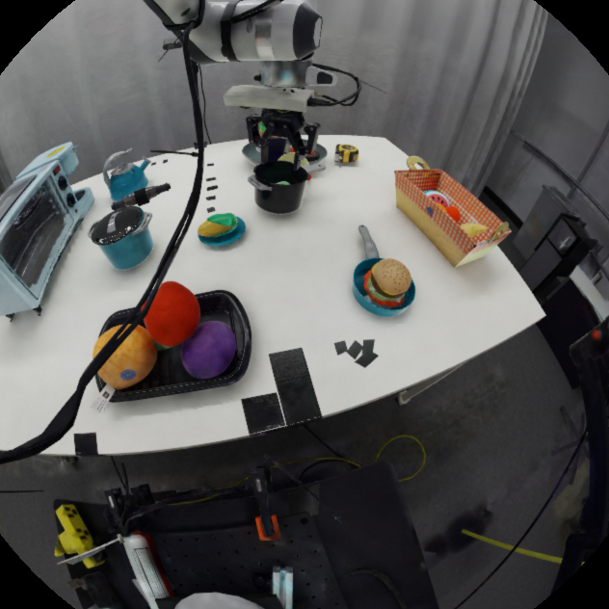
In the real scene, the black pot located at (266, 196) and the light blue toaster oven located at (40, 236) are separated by 511 mm, point to point.
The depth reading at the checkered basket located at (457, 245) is 463 mm.
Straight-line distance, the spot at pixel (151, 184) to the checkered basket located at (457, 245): 798 mm.
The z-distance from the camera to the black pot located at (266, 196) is 496 mm.
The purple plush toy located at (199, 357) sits 297 mm from the camera.
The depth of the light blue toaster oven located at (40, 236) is 342 mm.
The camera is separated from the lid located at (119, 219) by 387 mm.
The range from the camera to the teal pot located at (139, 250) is 422 mm.
